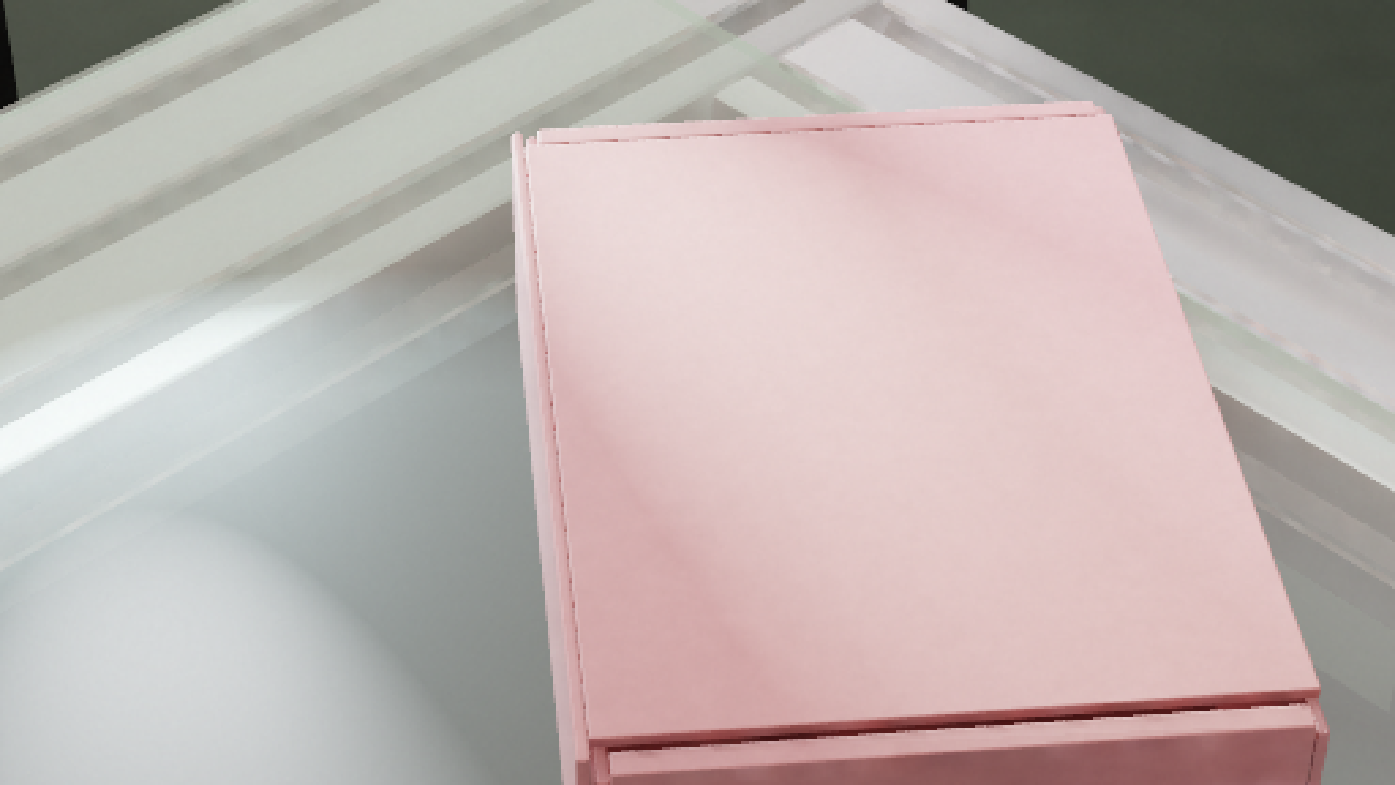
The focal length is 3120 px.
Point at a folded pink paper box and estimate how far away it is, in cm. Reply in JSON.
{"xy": [777, 464], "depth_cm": 46.2}
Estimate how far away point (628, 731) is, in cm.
41.9
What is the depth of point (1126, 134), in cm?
60.7
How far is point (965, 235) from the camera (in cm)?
50.6
